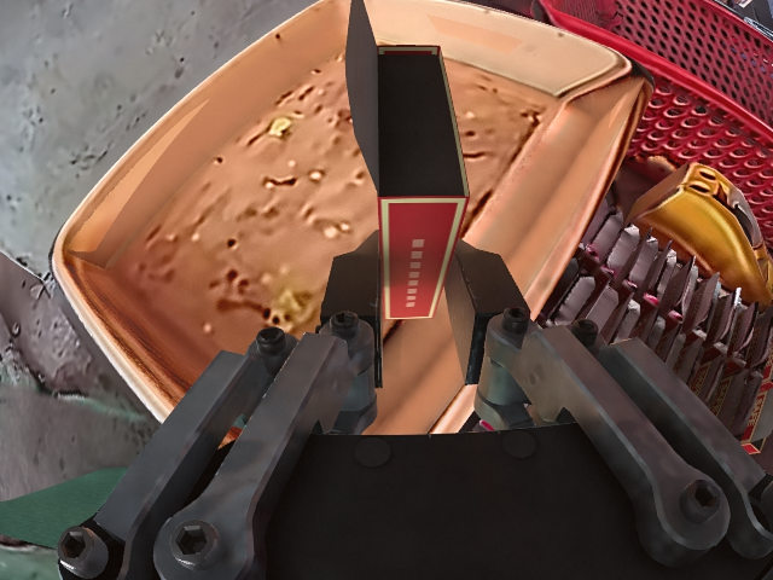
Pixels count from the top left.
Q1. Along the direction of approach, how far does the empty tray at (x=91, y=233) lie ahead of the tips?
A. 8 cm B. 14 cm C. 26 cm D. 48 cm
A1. B.

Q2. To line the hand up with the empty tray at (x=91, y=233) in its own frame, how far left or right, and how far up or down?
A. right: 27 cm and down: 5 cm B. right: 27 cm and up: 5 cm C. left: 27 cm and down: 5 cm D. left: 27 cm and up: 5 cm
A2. C.

